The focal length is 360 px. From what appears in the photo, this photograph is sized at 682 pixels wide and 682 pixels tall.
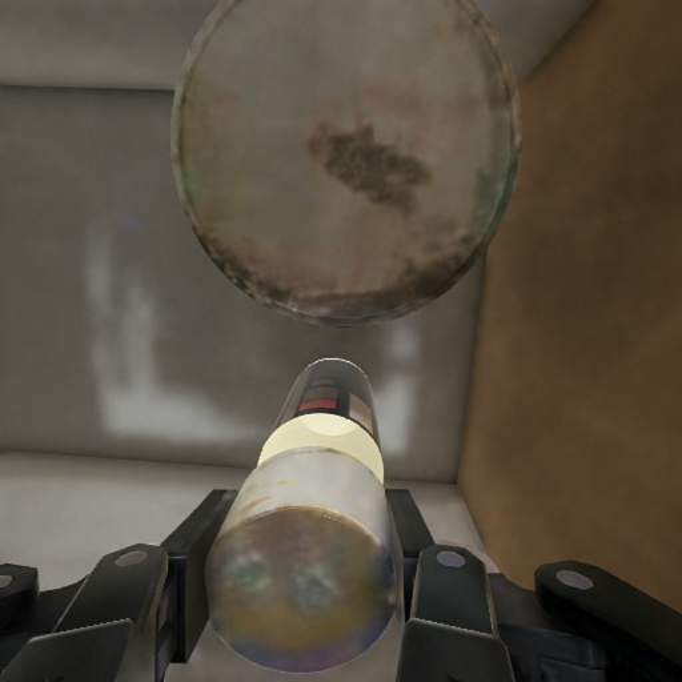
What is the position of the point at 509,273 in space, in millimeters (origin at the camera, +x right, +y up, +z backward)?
(88, 35, -187)

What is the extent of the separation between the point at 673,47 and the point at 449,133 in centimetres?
6.6

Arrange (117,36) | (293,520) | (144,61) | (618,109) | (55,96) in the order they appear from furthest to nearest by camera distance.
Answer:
(55,96), (144,61), (117,36), (618,109), (293,520)

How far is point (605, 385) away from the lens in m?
0.110

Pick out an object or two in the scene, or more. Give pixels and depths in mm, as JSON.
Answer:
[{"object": "round whitish container", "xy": [392, 163], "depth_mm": 88}]

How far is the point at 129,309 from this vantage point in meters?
0.240

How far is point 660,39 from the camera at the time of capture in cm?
9.7

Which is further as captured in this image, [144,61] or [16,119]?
[16,119]

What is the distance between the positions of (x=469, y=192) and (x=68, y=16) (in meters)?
0.186

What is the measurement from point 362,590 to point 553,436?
3.82 inches

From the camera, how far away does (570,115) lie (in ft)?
0.454

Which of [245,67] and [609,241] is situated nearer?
[245,67]

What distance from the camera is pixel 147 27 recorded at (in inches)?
6.05

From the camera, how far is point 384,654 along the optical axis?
140mm

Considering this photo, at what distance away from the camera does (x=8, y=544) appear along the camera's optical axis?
18.4 cm

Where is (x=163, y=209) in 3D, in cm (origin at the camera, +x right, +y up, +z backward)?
(-11.2, 8.3, -22.5)

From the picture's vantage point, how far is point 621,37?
0.112 metres

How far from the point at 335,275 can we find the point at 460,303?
15.4 centimetres
